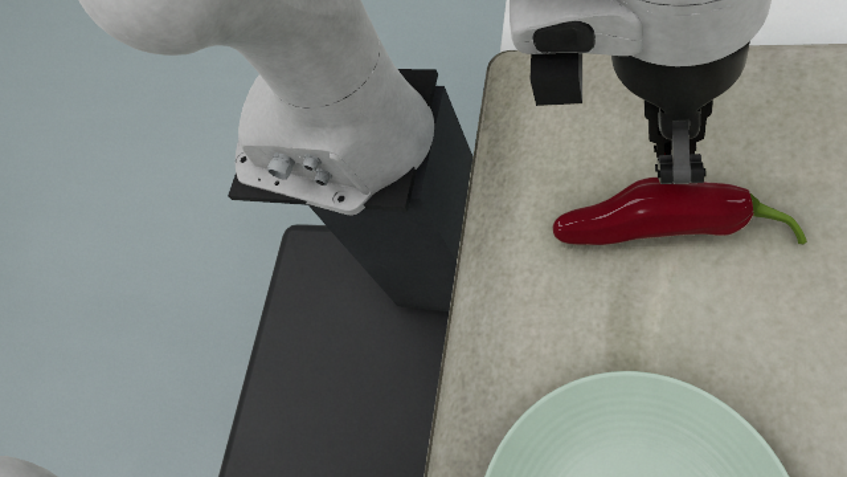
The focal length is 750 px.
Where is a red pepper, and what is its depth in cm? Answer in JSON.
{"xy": [732, 204], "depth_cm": 52.7}
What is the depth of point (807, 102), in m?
0.594
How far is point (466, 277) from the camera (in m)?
0.591
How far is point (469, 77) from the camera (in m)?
1.687
